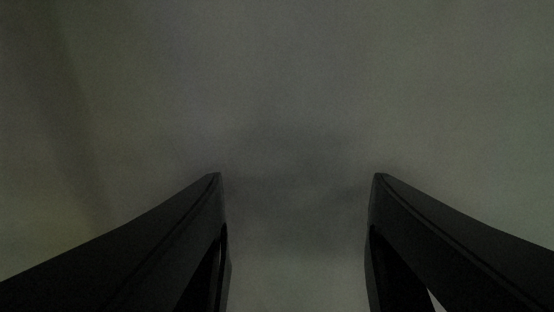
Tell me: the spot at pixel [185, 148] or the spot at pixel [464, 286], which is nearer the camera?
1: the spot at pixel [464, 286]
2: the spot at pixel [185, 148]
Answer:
1
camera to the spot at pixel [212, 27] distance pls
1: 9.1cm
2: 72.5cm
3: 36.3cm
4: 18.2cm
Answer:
1
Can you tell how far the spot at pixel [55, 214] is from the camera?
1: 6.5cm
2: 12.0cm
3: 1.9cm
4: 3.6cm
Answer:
2
